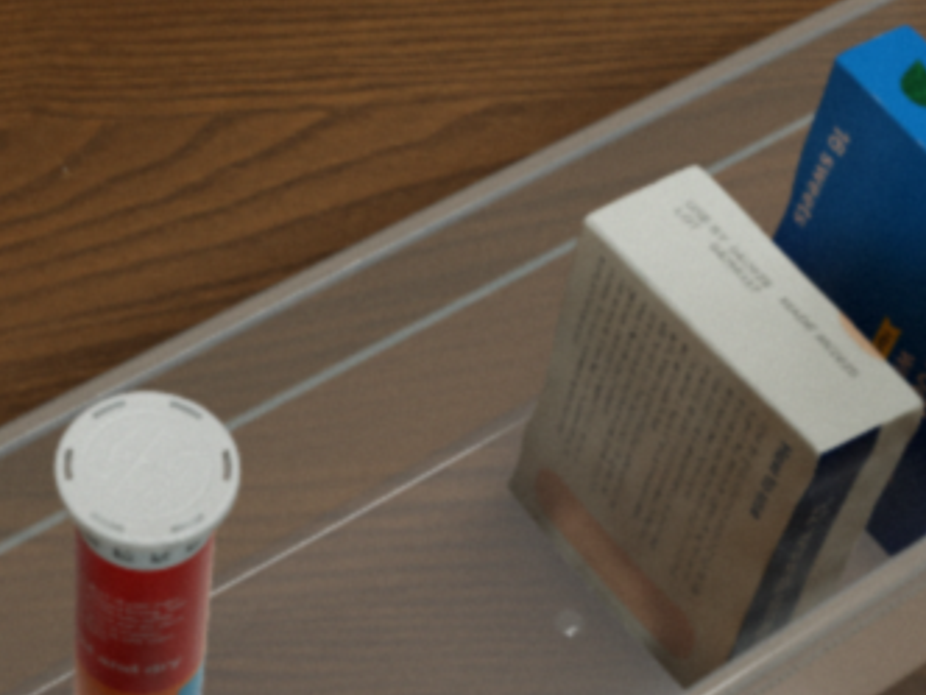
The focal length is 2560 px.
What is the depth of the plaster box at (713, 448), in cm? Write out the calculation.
Physical size ≈ 9.5 cm
Edge pixels: (565, 290), (839, 583)
Apparent size = sqrt((839 - 565)^2 + (583 - 290)^2) = 401 px
Distance from the camera = focal length * physical size / apparent size = 2560 * 9.5 / 401 = 60.6 cm
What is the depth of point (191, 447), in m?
0.482
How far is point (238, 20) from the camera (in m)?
0.736
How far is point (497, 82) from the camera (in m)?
0.734
